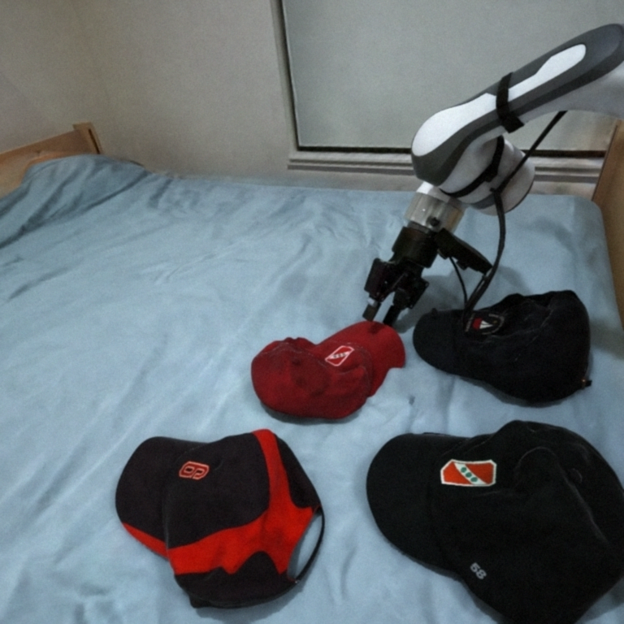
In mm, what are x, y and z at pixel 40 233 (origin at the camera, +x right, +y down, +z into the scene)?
(-854, -246, 1257)

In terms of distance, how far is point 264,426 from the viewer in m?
0.617

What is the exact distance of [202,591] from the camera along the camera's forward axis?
0.396 m

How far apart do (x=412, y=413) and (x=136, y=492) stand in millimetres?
387

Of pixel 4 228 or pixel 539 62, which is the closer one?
pixel 539 62

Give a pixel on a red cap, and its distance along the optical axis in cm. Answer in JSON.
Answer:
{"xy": [340, 370], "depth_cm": 62.6}

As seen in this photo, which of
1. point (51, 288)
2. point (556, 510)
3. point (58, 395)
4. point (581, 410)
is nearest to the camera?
point (556, 510)

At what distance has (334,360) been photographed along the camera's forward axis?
64.7cm

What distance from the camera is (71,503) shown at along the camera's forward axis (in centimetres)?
53.7

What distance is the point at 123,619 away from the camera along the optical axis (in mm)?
426

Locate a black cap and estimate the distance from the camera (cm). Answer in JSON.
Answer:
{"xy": [556, 334], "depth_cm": 53.8}

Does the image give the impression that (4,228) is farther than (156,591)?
Yes

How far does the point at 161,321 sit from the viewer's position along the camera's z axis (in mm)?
850

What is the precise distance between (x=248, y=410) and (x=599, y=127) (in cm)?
156.9

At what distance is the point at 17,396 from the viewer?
0.707m

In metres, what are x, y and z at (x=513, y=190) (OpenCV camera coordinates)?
(0.274, -0.165, 0.544)

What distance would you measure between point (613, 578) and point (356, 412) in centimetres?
33.8

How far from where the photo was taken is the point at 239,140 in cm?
193.6

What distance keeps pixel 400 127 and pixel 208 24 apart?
91.5 centimetres
